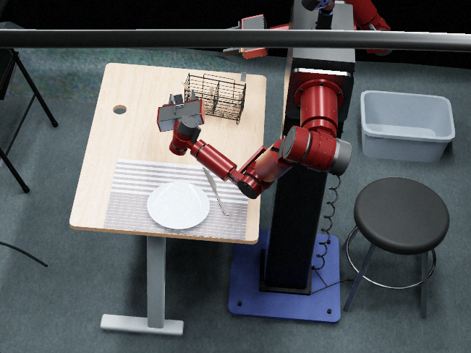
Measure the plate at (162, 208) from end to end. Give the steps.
Actual size ≈ 20.0 cm
Opposite edges: (147, 205), (209, 205)
Apparent size = 209 - 147 = 62 px
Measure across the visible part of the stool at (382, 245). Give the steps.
Actual size ≈ 33.7 cm
Opposite edges: (348, 237), (436, 259)
Apparent size = sqrt((436 - 348)^2 + (259 - 237)^2) = 91 px
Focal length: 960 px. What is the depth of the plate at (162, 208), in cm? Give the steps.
Depth = focal length * actual size / apparent size = 960 * 20.0 / 62 = 309.7 cm
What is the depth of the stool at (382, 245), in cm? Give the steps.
Depth = focal length * actual size / apparent size = 960 * 33.7 / 91 = 355.5 cm
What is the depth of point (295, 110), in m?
2.88
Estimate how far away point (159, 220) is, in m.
3.04
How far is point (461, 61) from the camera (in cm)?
445.6
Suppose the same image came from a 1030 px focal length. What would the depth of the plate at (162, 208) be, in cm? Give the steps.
Depth = focal length * actual size / apparent size = 1030 * 20.0 / 62 = 332.3 cm
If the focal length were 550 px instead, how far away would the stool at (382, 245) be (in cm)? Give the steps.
Depth = focal length * actual size / apparent size = 550 * 33.7 / 91 = 203.7 cm
